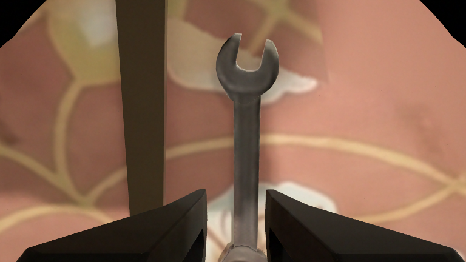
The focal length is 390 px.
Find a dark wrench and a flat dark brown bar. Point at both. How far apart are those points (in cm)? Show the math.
Dark wrench: at (255, 86), depth ~ 13.7 cm
Flat dark brown bar: at (131, 16), depth ~ 12.9 cm
Difference across the image ~ 4.7 cm
Depth difference = 13.7 - 12.9 = 0.8 cm
Total distance = sqrt(difference across the image**2 + depth difference**2) = sqrt(4.7**2 + 0.8**2) = 4.8 cm
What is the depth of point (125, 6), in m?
0.128
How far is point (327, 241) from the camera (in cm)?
6.1
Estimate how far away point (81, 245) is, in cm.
5.8
